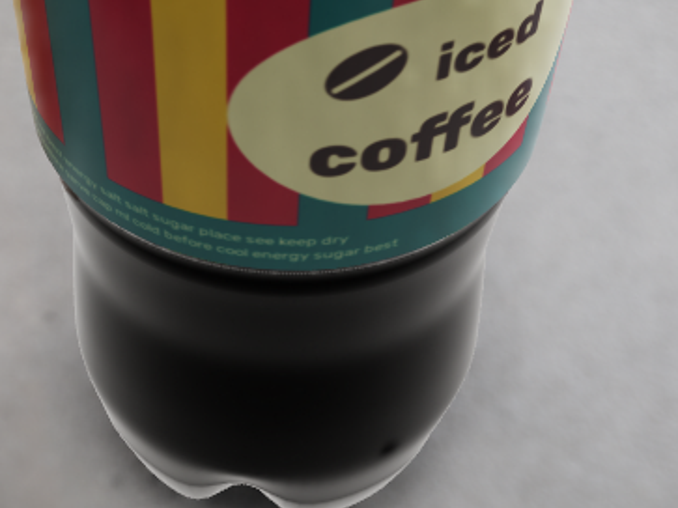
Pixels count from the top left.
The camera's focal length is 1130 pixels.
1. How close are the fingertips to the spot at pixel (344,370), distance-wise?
The spot at pixel (344,370) is 4.1cm away.
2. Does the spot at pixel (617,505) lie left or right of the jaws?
It's right for the spot at pixel (617,505).
